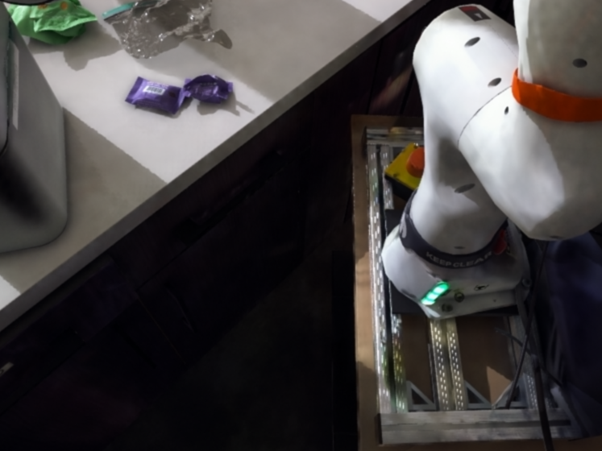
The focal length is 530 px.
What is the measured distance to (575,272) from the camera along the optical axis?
0.739 metres

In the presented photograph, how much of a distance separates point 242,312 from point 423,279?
29.69 inches

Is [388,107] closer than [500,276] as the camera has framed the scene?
No

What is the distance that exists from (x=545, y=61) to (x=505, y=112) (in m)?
0.063

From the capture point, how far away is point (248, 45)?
0.854 metres

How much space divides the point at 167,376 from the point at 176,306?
1.031 ft

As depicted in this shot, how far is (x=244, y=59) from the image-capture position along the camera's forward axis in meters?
0.840

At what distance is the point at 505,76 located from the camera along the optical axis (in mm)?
450

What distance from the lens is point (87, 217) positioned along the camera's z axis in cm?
70.4

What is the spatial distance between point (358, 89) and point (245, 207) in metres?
0.312

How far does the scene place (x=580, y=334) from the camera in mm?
697

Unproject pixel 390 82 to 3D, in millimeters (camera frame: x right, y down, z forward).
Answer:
(188, -300, 1097)

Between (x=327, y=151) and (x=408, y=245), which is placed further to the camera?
(x=327, y=151)

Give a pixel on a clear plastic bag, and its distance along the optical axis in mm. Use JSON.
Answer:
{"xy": [185, 12], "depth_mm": 846}

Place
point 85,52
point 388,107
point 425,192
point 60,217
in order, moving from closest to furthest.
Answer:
point 425,192, point 60,217, point 85,52, point 388,107

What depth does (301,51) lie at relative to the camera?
853 millimetres

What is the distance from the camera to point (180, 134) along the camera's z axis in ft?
2.525

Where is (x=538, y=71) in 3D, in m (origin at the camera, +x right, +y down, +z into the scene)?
(0.178, -0.115, 0.384)
